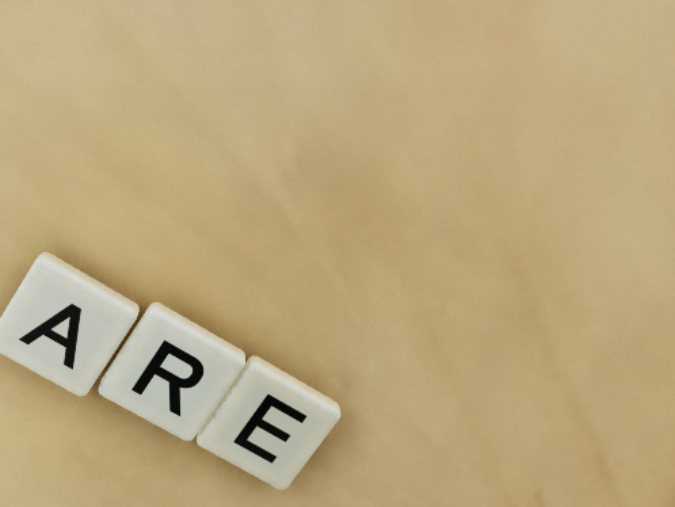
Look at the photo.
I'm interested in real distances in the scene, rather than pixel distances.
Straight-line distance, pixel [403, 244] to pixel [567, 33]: 41 millimeters.
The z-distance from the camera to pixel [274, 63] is 127 millimeters.
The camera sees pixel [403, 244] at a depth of 138 millimeters.
